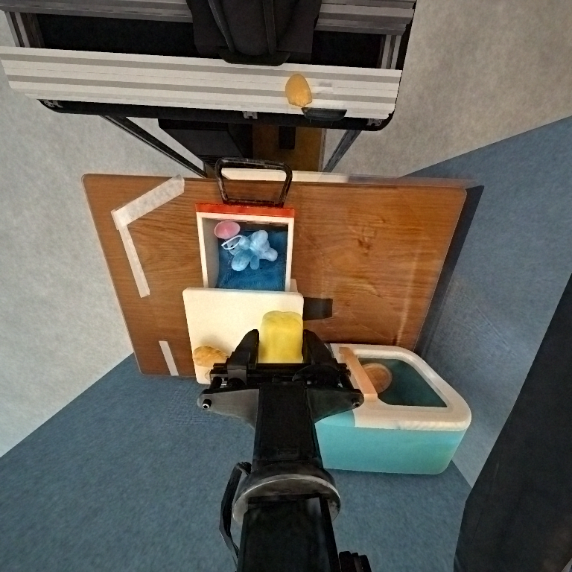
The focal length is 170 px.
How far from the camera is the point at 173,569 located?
0.550ft

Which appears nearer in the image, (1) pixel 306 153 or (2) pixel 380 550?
(2) pixel 380 550

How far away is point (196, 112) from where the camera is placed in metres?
0.247

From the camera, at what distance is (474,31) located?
65.5 cm

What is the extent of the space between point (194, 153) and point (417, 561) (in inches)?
34.76

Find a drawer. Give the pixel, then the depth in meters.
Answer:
[249,217], 0.190 meters

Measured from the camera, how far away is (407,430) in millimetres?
201

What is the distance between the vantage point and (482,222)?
25.9 centimetres

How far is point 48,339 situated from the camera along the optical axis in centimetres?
114.5

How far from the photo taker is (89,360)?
1201 mm

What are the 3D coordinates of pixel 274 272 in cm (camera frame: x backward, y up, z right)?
(-25.3, 2.1, -1.8)

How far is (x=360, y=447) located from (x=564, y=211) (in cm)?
37.0

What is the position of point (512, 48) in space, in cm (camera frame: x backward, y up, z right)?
(-66.8, 95.1, 90.4)

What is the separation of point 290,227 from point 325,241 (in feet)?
0.348

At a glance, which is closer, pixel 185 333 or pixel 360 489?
pixel 360 489

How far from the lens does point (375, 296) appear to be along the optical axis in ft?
1.013

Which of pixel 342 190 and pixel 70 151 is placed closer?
pixel 342 190

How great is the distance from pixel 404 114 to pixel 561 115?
684mm
